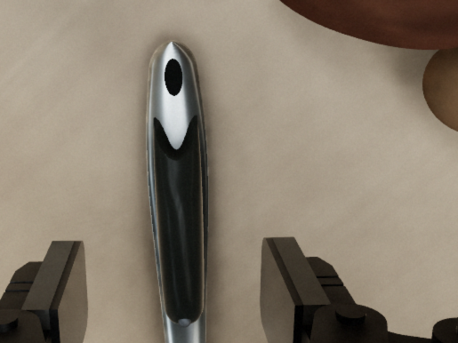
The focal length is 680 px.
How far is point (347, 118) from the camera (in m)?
0.23
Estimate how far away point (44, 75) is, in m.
0.22
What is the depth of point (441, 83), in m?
0.18
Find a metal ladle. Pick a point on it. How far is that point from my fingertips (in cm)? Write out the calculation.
Where the fingertips would meet: at (173, 286), depth ≈ 15.5 cm
Metal ladle: at (180, 257), depth ≈ 22.1 cm
Ahead = object depth - fingertip depth = 22.1 - 15.5 = 6.6 cm
Right of the fingertips ≈ 0.2 cm
Down from the fingertips ≈ -0.2 cm
Straight-line distance = √(ahead² + right² + down²) = √(6.6² + 0.2² + (-0.2)²) = 6.6 cm
